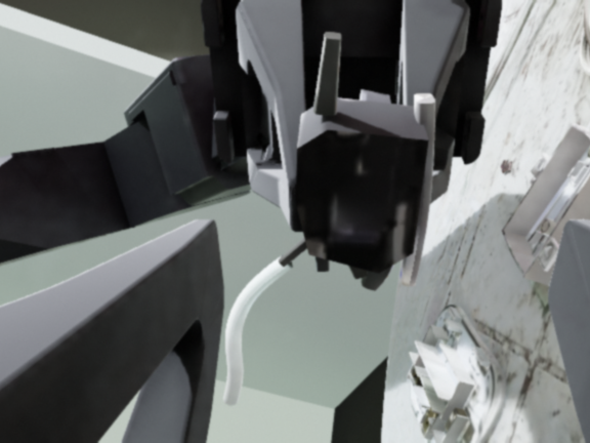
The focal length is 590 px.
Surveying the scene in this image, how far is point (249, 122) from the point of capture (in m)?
0.20

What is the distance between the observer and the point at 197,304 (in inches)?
2.75

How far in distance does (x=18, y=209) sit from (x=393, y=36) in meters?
0.41

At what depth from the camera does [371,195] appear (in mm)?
123

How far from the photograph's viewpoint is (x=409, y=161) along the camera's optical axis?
11.8 cm

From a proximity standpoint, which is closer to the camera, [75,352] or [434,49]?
[75,352]

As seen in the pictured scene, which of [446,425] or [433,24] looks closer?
[433,24]

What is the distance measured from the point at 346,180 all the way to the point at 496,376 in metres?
0.24

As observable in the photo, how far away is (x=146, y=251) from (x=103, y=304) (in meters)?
0.02

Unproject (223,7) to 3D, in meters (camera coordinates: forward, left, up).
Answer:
(0.208, 0.025, 0.075)

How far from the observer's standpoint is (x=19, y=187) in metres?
0.50

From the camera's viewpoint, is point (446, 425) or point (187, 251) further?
point (446, 425)

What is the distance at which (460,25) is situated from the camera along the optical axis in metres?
0.17

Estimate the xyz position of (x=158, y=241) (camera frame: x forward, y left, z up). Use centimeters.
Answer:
(6.7, 1.5, -0.2)

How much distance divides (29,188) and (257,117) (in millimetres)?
372

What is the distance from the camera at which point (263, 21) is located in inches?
6.78

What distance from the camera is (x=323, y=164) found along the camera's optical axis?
0.392 ft

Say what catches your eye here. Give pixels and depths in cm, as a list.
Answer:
- black switch (376,211): 12.5 cm
